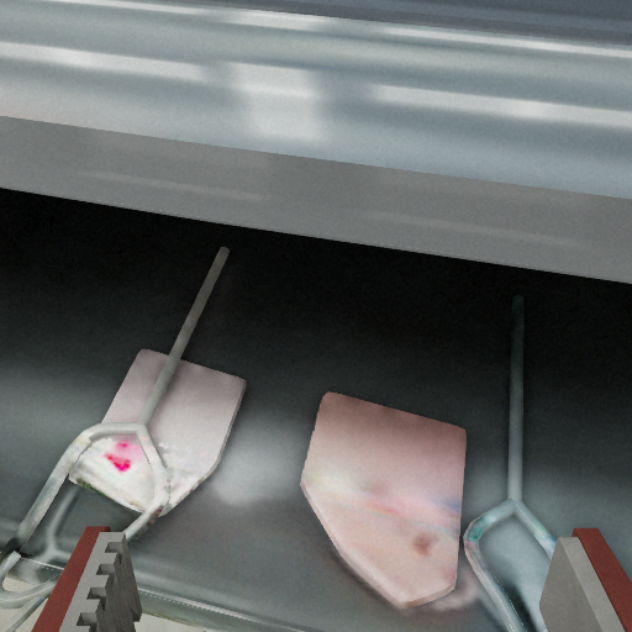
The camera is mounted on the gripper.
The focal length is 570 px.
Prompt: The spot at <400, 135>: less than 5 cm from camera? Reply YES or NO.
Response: NO.

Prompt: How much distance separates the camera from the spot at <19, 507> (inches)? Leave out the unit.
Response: 20.6

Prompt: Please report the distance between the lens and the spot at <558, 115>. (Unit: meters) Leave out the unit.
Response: 0.124

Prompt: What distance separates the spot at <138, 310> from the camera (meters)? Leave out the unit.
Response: 0.669

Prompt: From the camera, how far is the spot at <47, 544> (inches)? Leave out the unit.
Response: 19.8

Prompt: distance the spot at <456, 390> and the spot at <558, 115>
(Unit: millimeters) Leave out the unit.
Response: 498

